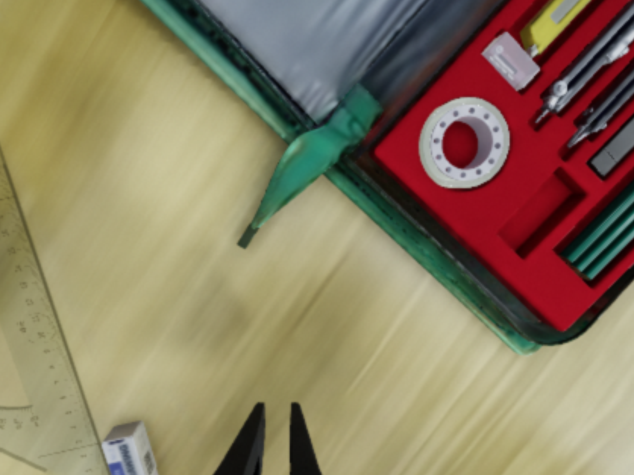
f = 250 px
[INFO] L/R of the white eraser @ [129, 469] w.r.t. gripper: Left
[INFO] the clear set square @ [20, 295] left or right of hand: Left
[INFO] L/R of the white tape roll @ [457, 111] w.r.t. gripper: Right
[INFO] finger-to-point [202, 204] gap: 0.105 m
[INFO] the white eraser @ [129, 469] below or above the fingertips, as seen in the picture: Below
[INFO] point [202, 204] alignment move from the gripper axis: Left 0.046 m / up 0.077 m
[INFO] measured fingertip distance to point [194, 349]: 0.074 m
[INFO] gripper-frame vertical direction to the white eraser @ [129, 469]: Down
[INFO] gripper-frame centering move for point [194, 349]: Left 0.054 m / down 0.010 m
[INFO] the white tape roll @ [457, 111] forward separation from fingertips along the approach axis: 0.044 m
